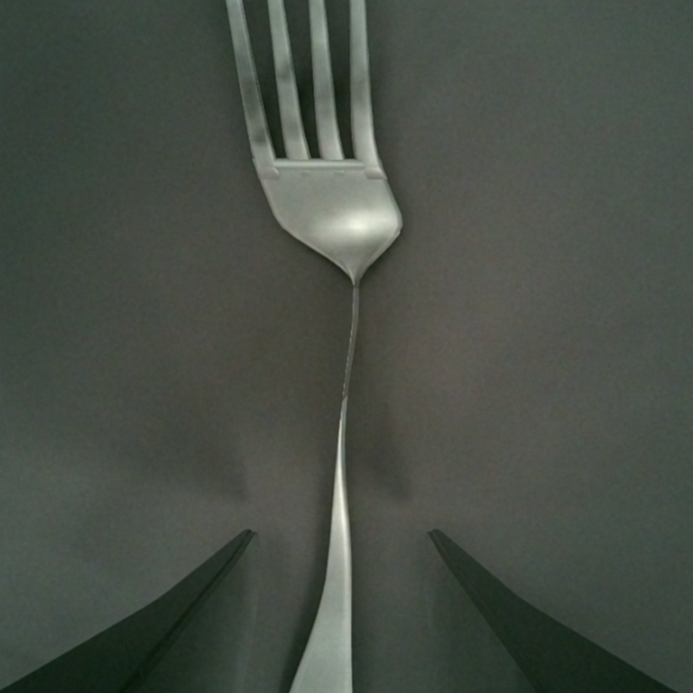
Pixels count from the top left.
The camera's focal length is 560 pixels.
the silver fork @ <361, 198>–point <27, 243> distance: 6.4 centimetres.
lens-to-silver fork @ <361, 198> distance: 10.1 centimetres.
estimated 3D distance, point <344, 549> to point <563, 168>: 8.7 centimetres.
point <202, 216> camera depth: 10.5 centimetres.
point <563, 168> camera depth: 10.2 centimetres.
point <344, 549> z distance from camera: 11.8 centimetres.
